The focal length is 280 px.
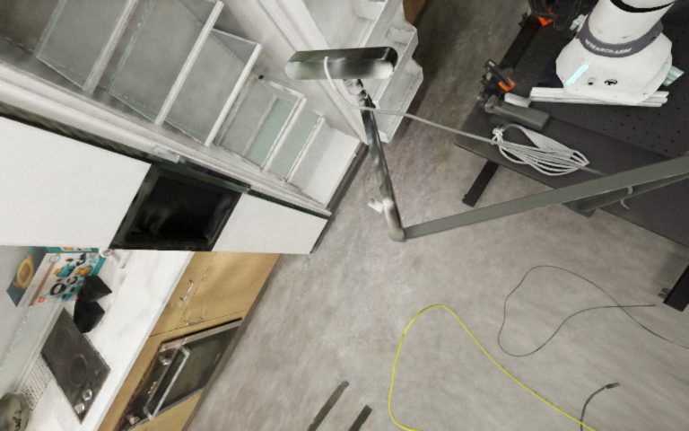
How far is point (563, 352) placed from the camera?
1428 mm

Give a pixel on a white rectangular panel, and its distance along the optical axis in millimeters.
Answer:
[93,167], 644 millimeters

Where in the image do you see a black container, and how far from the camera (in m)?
[86,321], 1.281 m

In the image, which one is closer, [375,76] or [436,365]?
[375,76]

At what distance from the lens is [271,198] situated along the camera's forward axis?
4.062ft

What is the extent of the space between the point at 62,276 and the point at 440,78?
2.350m

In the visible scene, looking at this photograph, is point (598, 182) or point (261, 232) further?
point (261, 232)

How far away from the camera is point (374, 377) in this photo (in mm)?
1725

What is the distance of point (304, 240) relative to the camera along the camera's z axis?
1704 millimetres

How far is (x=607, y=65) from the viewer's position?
2.010ft

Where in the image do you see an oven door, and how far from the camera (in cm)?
(214, 339), 174.9 cm

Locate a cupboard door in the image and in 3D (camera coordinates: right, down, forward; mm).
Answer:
(224, 282), at (-684, 382, 1578)

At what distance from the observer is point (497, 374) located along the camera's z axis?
1.511 meters

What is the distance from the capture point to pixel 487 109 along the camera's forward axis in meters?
0.786

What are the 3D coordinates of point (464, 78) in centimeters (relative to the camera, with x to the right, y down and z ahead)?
(77.6, -88.6, 178.9)

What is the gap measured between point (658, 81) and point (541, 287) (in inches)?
45.66

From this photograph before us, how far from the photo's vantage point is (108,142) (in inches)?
25.27

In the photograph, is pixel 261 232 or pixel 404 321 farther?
pixel 404 321

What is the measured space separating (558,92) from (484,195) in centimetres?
99.6

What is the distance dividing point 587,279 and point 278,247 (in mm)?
1624

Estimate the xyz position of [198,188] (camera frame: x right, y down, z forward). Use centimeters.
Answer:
(-50.2, -9.4, 95.2)
